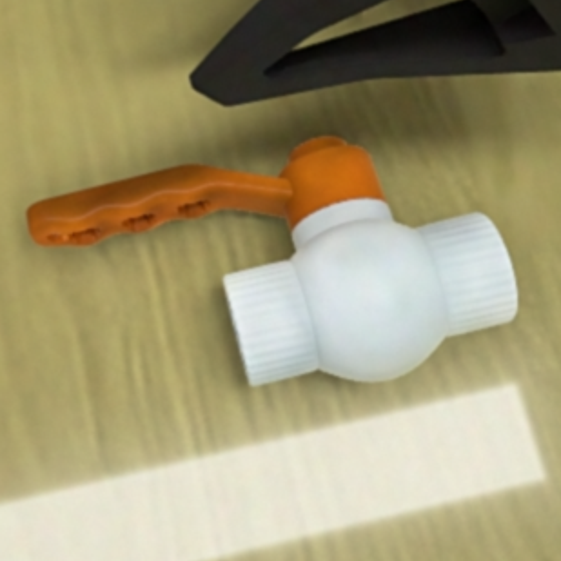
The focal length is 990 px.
The white ball valve at [445, 282] and point [378, 235] sit about 2.0 centimetres from each other.
The camera sees the white ball valve at [445, 282] at a depth of 25.2 centimetres.
The z-distance from the camera to point [501, 289] is 25.5 centimetres.
The depth at point [93, 246] is 28.4 centimetres.
The camera is separated from point [324, 523] by 27.6 centimetres.
Along the camera's viewing axis, point [409, 175] is 29.5 centimetres out.
The distance from the camera to point [247, 394] is 28.0 centimetres.
